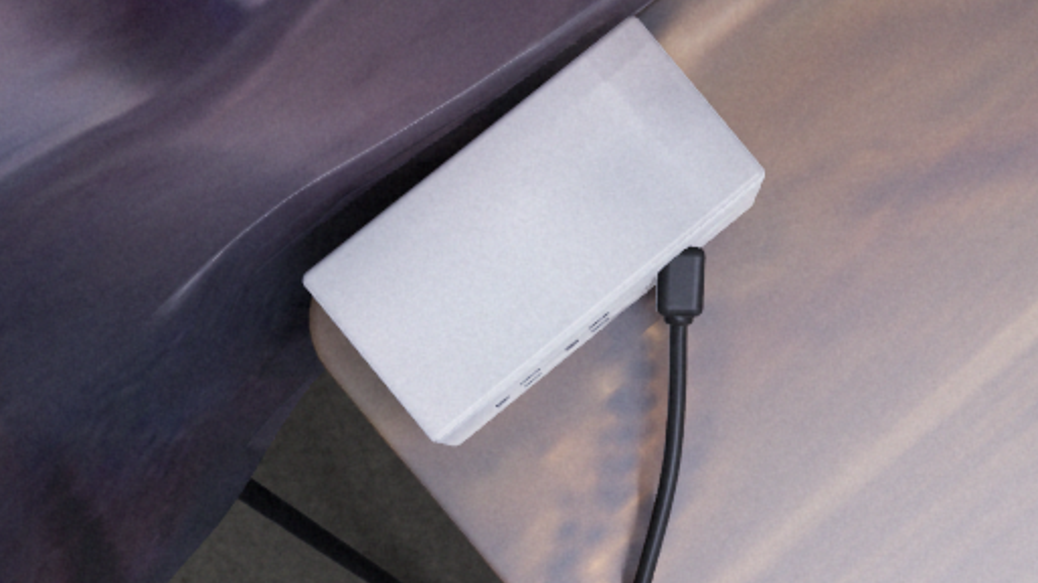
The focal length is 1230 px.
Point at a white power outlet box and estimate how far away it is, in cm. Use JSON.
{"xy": [516, 274], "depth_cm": 40.0}
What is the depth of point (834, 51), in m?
0.459
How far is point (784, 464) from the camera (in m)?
0.450
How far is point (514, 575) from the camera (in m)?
0.442
